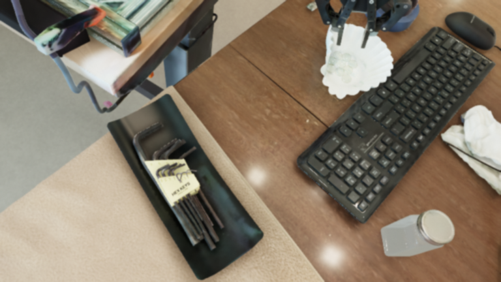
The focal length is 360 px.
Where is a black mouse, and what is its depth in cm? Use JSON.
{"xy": [471, 24], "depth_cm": 72.4}
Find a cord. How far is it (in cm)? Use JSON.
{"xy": [57, 60], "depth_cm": 51.0}
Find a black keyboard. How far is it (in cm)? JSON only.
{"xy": [408, 100], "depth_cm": 63.7}
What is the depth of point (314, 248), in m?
0.52
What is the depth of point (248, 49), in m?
0.65
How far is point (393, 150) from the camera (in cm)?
58.4
